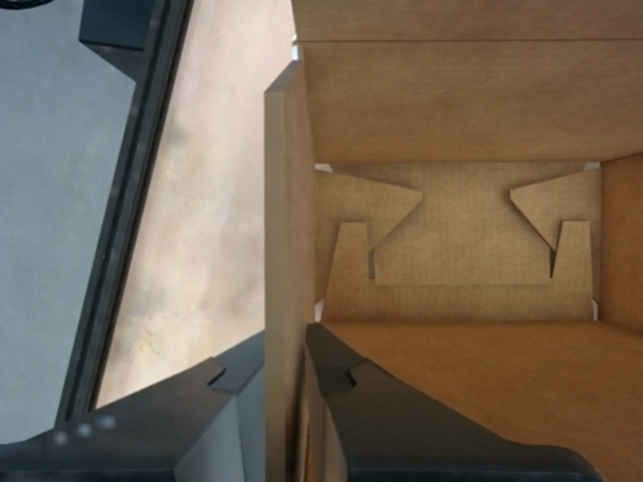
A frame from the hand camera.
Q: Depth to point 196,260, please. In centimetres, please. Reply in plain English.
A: In camera coordinates, point 196,260 has a depth of 33.6 centimetres.
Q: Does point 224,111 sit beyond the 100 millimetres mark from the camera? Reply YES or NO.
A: YES
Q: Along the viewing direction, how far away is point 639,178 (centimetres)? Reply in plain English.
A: Along the camera's viewing axis, point 639,178 is 26.2 centimetres out.
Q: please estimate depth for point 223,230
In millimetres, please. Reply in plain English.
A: Looking through the camera, point 223,230 is about 335 millimetres away.
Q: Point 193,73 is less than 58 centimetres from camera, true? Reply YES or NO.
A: YES
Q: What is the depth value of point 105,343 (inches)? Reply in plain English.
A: Relative to the camera, point 105,343 sits at a depth of 13.1 inches.
